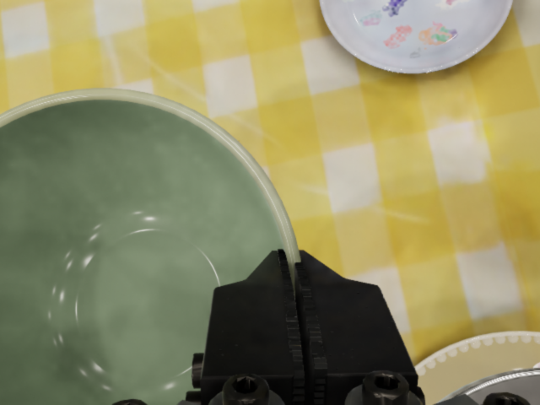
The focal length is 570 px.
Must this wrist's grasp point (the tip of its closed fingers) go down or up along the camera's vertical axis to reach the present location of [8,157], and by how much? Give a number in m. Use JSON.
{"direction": "up", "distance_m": 0.024}

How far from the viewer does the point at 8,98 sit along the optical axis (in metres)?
0.32

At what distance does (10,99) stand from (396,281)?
0.23 m

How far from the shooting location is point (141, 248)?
16.9 centimetres

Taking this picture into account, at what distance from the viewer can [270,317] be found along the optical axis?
88 mm

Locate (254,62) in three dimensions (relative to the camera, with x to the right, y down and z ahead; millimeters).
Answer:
(-8, -74, 301)

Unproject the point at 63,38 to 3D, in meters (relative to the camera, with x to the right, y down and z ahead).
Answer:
(-0.115, -0.091, 0.321)

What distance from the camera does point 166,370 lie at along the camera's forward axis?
16.1cm

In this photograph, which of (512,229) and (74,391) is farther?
(512,229)

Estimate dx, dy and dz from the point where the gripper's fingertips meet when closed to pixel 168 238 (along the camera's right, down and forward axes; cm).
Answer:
(-3.4, -0.3, 3.3)

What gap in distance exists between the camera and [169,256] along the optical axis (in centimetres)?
16.8

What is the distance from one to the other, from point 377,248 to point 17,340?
0.17m

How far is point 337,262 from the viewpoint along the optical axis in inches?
10.75

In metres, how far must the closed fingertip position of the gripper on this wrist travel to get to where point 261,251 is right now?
0.01

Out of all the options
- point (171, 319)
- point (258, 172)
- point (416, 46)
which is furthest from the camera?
point (416, 46)

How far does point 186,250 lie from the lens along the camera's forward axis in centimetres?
16.7

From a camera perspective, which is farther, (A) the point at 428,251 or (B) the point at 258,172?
(A) the point at 428,251

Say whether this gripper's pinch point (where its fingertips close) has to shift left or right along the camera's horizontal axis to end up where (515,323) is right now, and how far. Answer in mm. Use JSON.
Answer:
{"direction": "right", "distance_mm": 105}

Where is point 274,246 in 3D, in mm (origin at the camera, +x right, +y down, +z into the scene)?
(1, 11, 138)

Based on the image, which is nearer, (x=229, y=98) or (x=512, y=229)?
(x=512, y=229)

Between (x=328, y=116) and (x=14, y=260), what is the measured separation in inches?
6.91

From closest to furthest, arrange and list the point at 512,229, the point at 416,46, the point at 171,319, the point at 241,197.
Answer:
the point at 241,197 → the point at 171,319 → the point at 512,229 → the point at 416,46

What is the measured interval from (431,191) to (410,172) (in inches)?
0.53

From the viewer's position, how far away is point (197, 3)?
1.030ft

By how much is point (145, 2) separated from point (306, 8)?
0.295 ft

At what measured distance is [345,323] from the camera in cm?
8.6

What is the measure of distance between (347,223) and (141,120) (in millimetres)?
156
